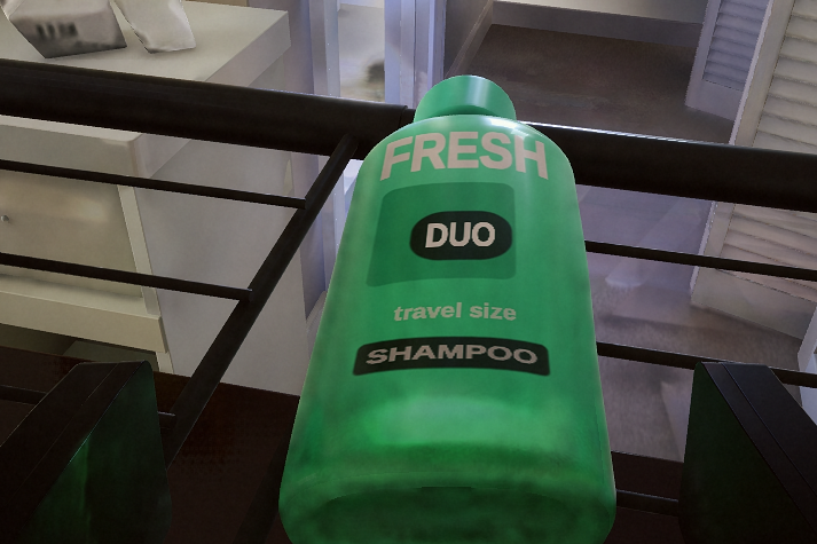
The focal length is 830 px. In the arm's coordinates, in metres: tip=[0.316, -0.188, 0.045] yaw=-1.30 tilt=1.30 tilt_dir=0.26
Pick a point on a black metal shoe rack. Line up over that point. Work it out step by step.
Black metal shoe rack: at (105, 95)
Going straight down, the gripper lands at: (421, 527)
Error right in the image ≈ -0.078 m
Error up in the image ≈ 0.121 m
Image right, in the arm's axes = (cos(yaw), sin(yaw)) = (cos(-1.30), sin(-1.30)) = (0.267, -0.964)
Image up, in the arm's axes = (-sin(yaw), cos(yaw)) = (0.964, 0.267)
Move = error right × image right + error up × image up = -0.078 × (0.267, -0.964) + 0.121 × (0.964, 0.267) = (0.096, 0.107) m
Target = tip + move = (0.316, -0.188) + (0.096, 0.107) = (0.412, -0.081) m
Distance to move = √(0.096² + 0.107²) = 0.144 m
Lined up to begin with (within 0.02 m)? 0.144 ≥ 0.02, so no
